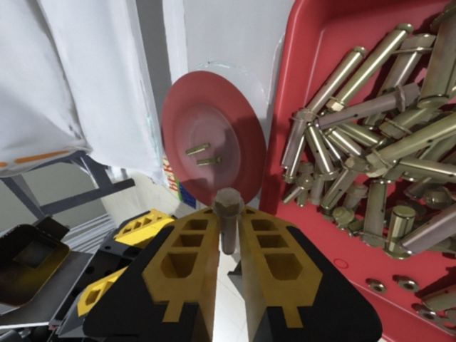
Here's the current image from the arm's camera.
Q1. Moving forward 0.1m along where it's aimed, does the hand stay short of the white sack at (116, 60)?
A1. Yes.

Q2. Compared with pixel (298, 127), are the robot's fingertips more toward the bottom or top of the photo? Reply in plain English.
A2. The robot's fingertips are nearer the bottom of the photo than pixel (298, 127).

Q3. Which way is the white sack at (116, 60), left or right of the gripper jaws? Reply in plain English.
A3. Aligning the TCP with the white sack at (116, 60) requires a shift to the left.

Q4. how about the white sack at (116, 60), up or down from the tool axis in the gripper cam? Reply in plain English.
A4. Aiming the end effector at the white sack at (116, 60) requires, in the camera image, a move up.

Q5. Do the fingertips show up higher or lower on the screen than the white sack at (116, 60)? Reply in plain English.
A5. The fingertips are lower in the picture.

